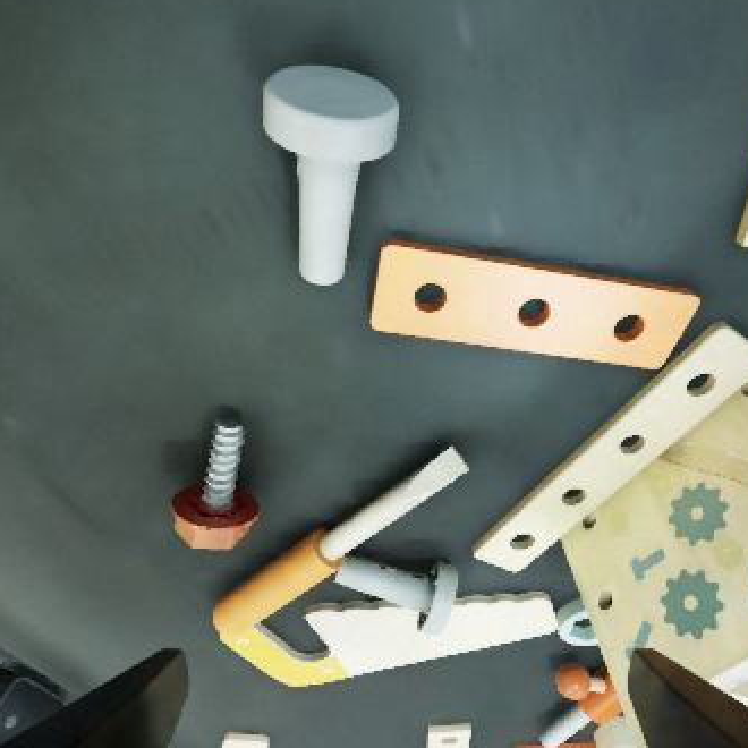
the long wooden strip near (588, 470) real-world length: 149 mm
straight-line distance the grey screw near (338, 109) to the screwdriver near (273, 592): 206 mm
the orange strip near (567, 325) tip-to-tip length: 110 mm
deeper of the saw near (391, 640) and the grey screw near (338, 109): The saw
